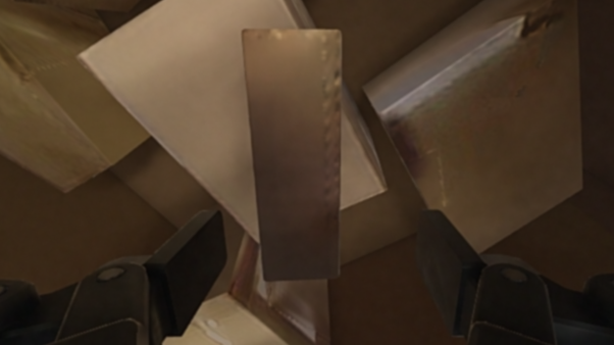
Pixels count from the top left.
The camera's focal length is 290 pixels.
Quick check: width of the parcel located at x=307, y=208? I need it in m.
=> Roughly 0.044 meters
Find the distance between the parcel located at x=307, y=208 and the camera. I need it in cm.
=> Roughly 15.8 centimeters
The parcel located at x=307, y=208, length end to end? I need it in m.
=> Roughly 0.129 meters
